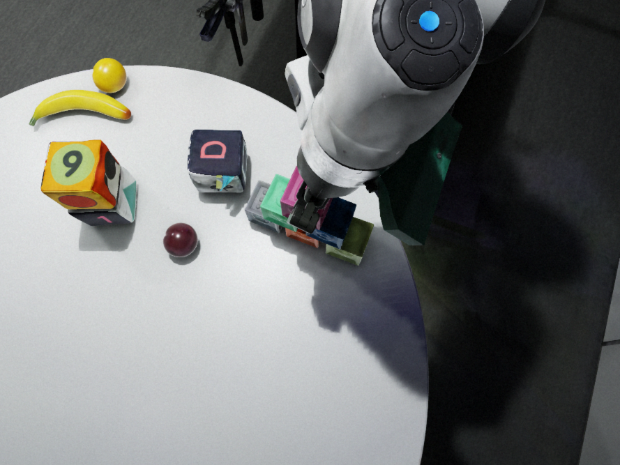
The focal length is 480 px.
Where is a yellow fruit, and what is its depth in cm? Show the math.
Location: (106, 70)
Endpoints: (97, 87), (120, 64)
Apparent size = sqrt((120 - 97)^2 + (87 - 64)^2) = 33 px
Real size: about 5.8 cm
Distance = focal length * real size / apparent size = 480 * 5.8 / 33 = 84.4 cm
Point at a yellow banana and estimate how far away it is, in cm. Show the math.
Location: (45, 106)
Endpoints: (35, 109), (120, 102)
Apparent size = sqrt((120 - 35)^2 + (109 - 102)^2) = 85 px
Real size: about 15.4 cm
Distance = focal length * real size / apparent size = 480 * 15.4 / 85 = 87.0 cm
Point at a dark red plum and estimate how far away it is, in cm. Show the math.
Location: (185, 242)
Endpoints: (168, 228), (192, 252)
Apparent size = sqrt((192 - 168)^2 + (252 - 228)^2) = 34 px
Real size: about 5.3 cm
Distance = focal length * real size / apparent size = 480 * 5.3 / 34 = 74.8 cm
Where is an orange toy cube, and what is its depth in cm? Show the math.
Location: (75, 164)
Endpoints: (43, 174), (119, 174)
Apparent size = 119 - 43 = 76 px
Real size: about 10.5 cm
Distance = focal length * real size / apparent size = 480 * 10.5 / 76 = 66.3 cm
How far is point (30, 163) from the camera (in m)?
0.84
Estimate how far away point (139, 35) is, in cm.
187.6
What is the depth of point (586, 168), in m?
1.50
